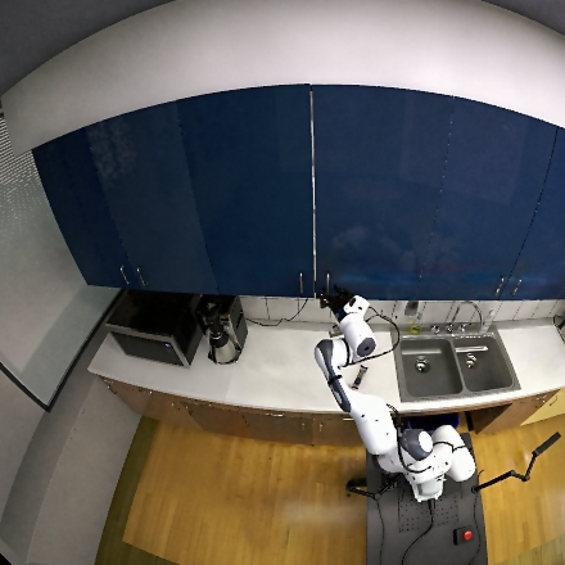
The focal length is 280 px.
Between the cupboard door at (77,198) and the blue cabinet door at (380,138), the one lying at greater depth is the cupboard door.
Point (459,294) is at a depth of 1084 millimetres.
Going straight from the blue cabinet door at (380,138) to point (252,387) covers 1364 millimetres.
